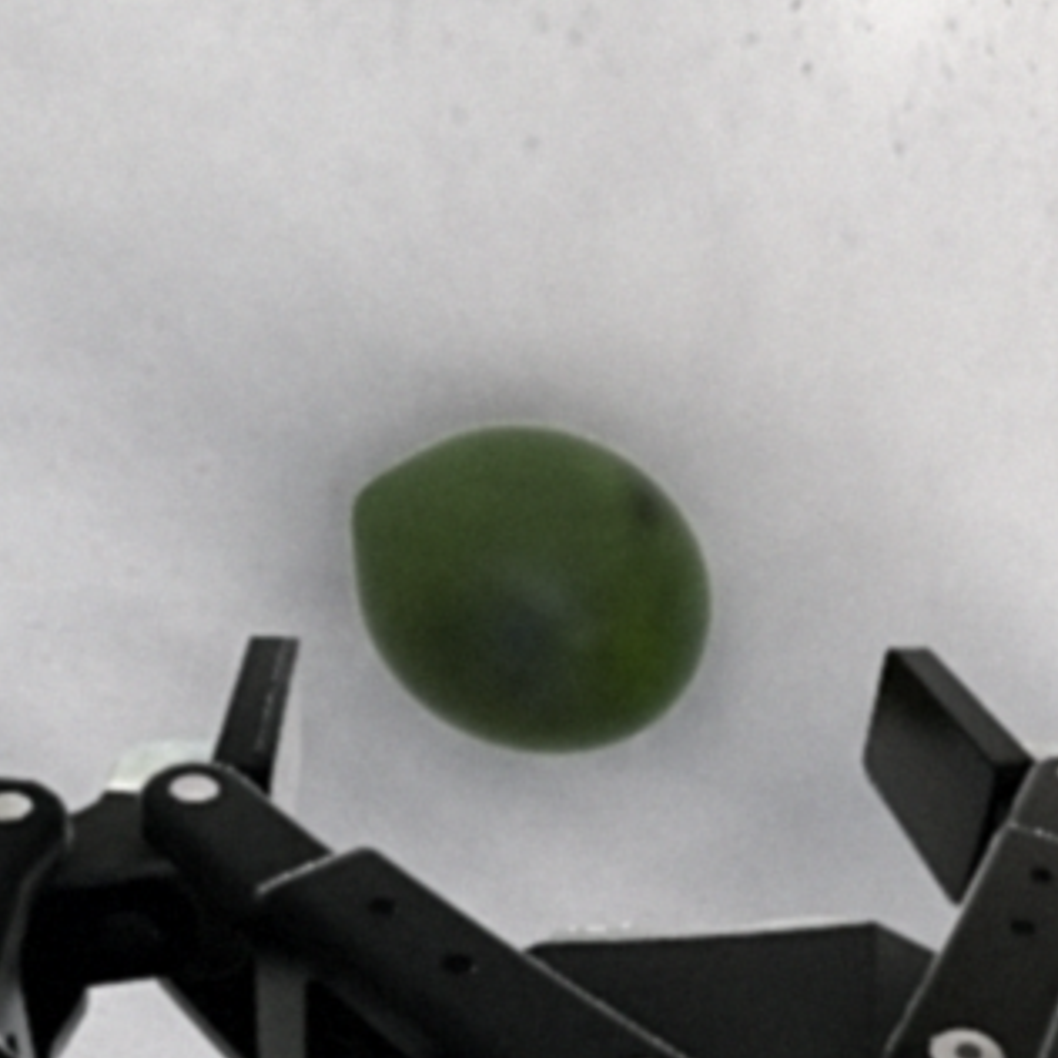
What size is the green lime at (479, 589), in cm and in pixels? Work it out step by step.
Actual span ≈ 6.1 cm
Opposite edges: (352, 589), (713, 589)
Apparent span = 713 − 352 = 361 px
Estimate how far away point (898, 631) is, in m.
0.239
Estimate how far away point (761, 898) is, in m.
0.271
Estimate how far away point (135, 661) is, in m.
0.240
